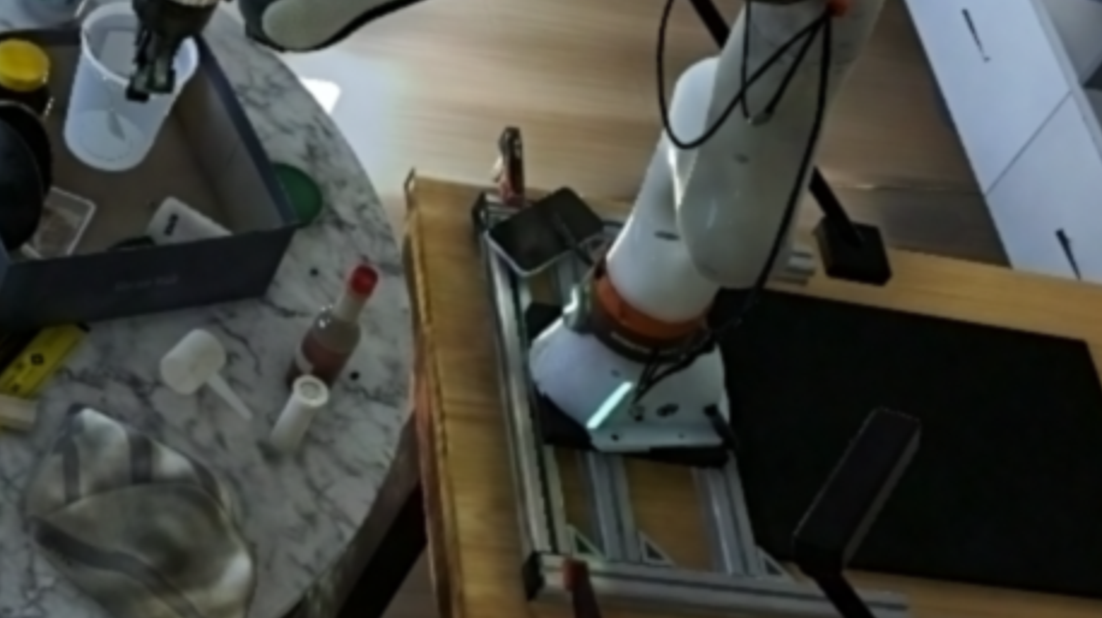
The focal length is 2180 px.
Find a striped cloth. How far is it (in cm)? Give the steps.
Position in the image: (176, 539)
Endpoints: (104, 607), (193, 459)
Span in pixels = sqrt((193 - 104)^2 + (607 - 459)^2) = 173 px
Actual span ≈ 15.4 cm
Depth = focal length * actual span / span in pixels = 2180 * 15.4 / 173 = 194.1 cm
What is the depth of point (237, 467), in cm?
206.8
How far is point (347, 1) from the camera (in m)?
1.811
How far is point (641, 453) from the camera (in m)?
2.241
